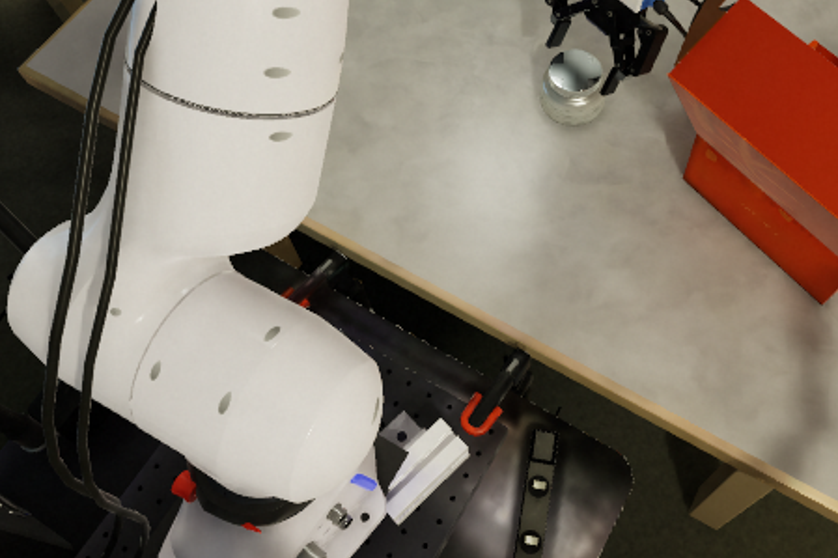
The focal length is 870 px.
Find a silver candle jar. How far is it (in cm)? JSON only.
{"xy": [586, 107], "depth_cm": 103.3}
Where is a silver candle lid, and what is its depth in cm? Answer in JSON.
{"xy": [585, 73], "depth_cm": 102.6}
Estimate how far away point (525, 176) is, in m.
1.03
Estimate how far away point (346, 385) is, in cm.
49.5
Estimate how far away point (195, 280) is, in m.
0.52
